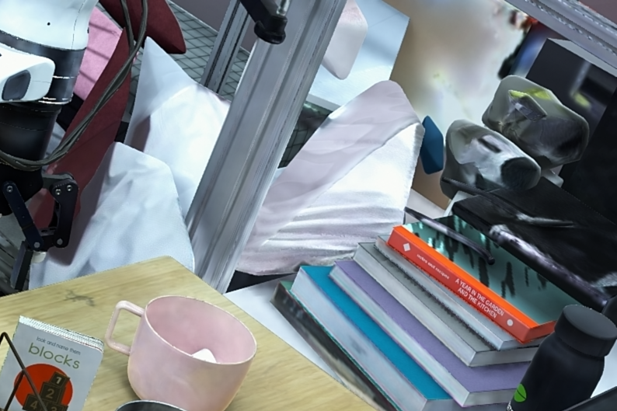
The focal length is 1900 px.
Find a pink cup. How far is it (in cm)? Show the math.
Position in the image: (193, 322)
Edges: (107, 328), (247, 375)
Span in pixels = √((247 - 107)² + (375 - 328)²) = 148 px
Real span ≈ 15.7 cm
Distance = focal length · real span / span in pixels = 1900 · 15.7 / 148 = 201.6 cm
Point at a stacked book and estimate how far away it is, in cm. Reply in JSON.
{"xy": [496, 386], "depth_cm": 223.6}
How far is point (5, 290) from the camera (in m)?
2.62
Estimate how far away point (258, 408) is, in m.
2.08
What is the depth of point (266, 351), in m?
2.20
